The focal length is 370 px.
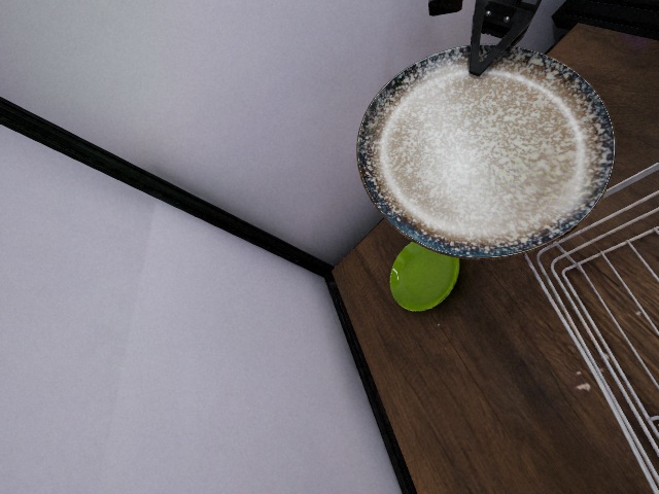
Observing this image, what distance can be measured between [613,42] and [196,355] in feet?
2.71

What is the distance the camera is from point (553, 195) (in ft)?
1.31

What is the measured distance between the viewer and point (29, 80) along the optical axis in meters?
0.58

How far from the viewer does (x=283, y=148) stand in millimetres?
757

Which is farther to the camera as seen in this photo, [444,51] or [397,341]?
[397,341]

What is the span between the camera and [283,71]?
66.6 cm

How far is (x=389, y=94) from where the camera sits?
0.47 metres

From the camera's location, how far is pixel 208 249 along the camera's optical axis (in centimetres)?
71.8

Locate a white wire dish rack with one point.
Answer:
(655, 447)

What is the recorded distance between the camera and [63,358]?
15.60 inches

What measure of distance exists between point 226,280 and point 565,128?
0.57m

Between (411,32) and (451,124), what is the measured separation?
0.34 meters

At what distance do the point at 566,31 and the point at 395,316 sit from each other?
2.243 ft

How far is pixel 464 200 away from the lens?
41.8 cm

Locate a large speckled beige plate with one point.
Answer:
(432,148)

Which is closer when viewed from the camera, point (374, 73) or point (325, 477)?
point (325, 477)

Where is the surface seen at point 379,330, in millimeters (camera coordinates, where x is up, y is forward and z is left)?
(-167, 734, -100)

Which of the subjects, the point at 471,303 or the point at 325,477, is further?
the point at 471,303

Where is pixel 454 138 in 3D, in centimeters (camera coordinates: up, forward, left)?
(13.0, 44.1, -15.0)
